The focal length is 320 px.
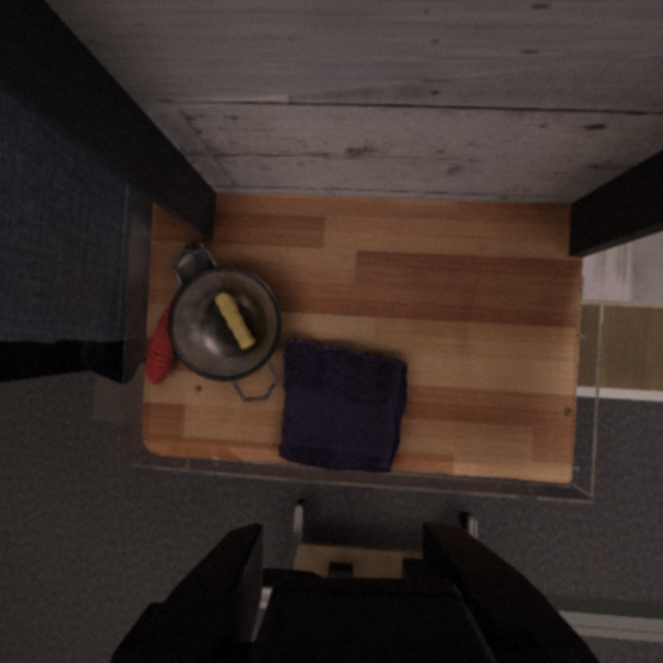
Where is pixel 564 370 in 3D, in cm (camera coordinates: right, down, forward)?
(20.9, 3.4, 28.9)

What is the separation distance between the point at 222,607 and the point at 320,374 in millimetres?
220

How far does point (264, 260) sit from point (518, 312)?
237 millimetres

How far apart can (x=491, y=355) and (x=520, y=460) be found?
0.322 feet

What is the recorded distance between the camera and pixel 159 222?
1.010ft

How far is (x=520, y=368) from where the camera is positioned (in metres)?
0.291

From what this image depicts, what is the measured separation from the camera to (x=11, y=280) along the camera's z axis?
0.667 ft

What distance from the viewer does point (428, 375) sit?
29.5cm

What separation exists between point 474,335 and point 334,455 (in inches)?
6.52

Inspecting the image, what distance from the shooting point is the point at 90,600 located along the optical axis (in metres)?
0.922

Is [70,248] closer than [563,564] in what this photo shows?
Yes

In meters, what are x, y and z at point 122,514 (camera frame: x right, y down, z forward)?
(-0.598, 0.521, 0.921)

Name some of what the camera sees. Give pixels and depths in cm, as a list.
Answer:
- purple cloth [355,423]: 28.2 cm
- silver metal container [199,352]: 29.1 cm
- yellow wavy stick [239,330]: 28.7 cm

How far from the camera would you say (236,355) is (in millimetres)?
298

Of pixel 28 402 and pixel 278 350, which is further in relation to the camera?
pixel 28 402

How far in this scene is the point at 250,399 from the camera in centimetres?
27.2

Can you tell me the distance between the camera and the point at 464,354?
11.55 inches

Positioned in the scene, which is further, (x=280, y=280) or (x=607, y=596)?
(x=607, y=596)
